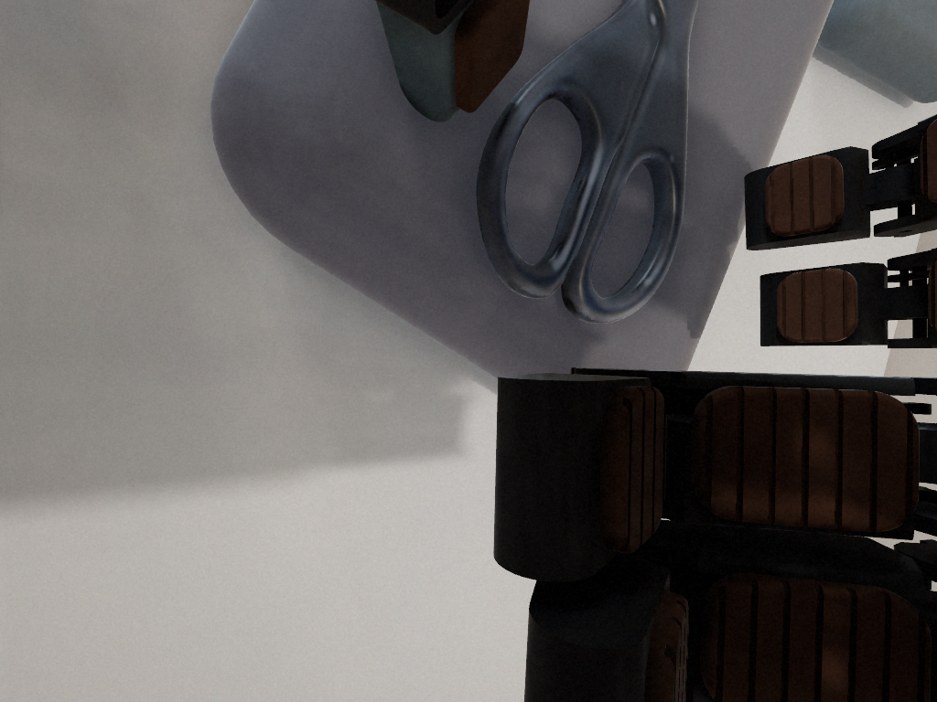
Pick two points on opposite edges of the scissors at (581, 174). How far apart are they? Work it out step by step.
True size ~ 6.3 cm
Edges: (571, 314), (592, 31)
Apparent size = sqrt((592 - 571)**2 + (314 - 31)**2) = 284 px
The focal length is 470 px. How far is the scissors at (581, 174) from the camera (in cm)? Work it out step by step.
Depth = focal length * true size / apparent size = 470 * 6.3 / 284 = 10.4 cm
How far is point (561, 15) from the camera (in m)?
0.10
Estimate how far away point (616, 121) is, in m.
0.11
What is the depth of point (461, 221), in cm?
10.3
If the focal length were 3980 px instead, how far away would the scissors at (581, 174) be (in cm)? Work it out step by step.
Depth = focal length * true size / apparent size = 3980 * 6.3 / 284 = 88.3 cm
